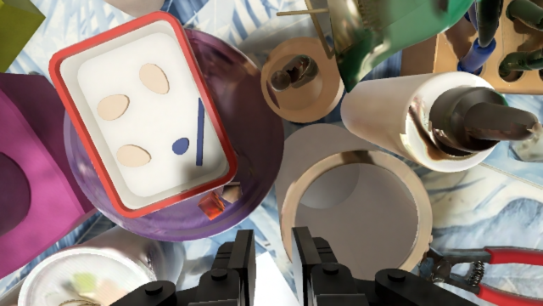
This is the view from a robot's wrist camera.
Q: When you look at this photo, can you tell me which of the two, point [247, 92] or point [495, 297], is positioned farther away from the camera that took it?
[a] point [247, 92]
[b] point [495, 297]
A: [b] point [495, 297]
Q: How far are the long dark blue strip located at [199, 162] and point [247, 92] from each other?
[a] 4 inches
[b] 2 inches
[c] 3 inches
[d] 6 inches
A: [c] 3 inches
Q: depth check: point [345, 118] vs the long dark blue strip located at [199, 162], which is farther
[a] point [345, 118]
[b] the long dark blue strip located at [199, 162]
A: [a] point [345, 118]
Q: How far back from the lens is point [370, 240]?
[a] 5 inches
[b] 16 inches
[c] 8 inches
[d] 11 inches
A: [d] 11 inches
